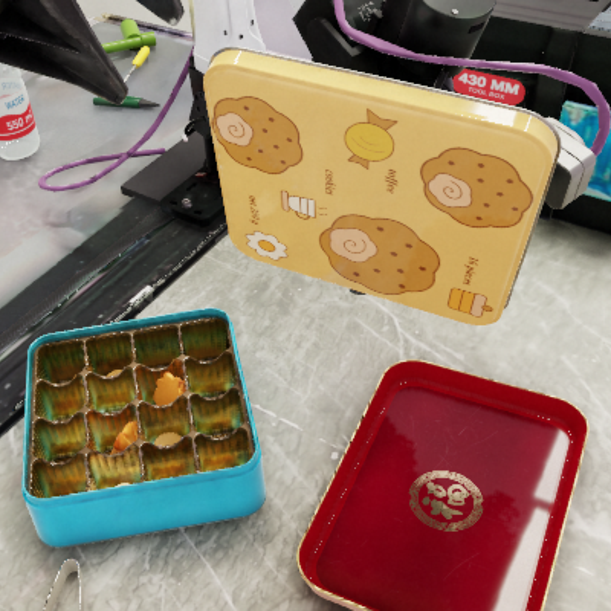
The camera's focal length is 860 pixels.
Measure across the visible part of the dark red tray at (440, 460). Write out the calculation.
True span ≈ 16.9 cm
Opposite edges: (334, 471), (563, 530)
Span in pixels = √((563 - 334)² + (530 - 471)²) = 236 px
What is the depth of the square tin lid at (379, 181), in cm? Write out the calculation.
True span ≈ 18.4 cm
Opposite edges: (210, 131), (534, 228)
Span in pixels = √((534 - 210)² + (228 - 131)²) = 338 px
Depth = focal length × true span / span in pixels = 860 × 18.4 / 338 = 46.8 cm
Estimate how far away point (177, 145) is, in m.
1.070
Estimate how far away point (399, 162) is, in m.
0.449
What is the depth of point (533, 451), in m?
0.687
